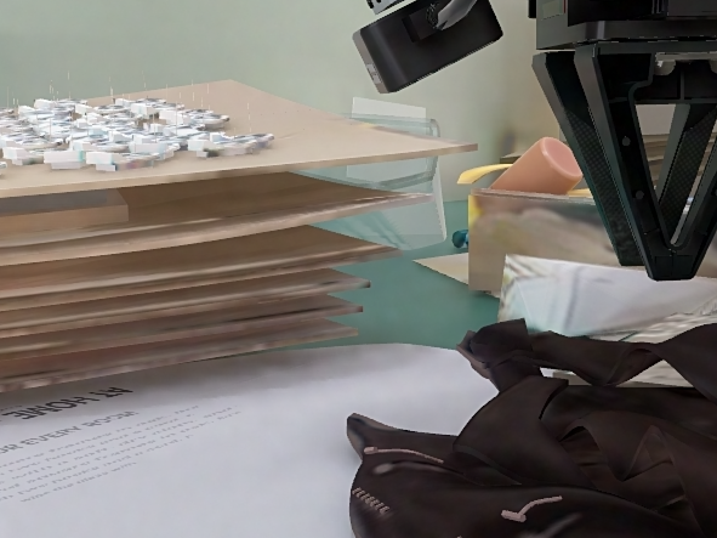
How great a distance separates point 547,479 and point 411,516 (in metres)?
0.04

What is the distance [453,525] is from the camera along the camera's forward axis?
286 millimetres

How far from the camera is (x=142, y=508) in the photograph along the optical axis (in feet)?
1.15

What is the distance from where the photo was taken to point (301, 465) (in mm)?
387

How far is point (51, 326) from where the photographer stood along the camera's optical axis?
0.46m

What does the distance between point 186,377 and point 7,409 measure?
0.277 feet

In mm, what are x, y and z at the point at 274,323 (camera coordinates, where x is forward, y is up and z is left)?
(511, -24, 36)

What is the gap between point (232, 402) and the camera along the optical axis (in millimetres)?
477

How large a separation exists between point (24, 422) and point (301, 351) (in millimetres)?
155

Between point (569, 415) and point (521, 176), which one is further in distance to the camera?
point (521, 176)

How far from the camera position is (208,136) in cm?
56.8

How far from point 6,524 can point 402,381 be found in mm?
195

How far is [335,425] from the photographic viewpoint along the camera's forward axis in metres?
0.43

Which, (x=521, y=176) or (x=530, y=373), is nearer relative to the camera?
(x=530, y=373)

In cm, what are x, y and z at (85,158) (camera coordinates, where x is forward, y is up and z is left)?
(50.5, 4.6, 11.5)

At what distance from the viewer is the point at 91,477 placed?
38.3 cm
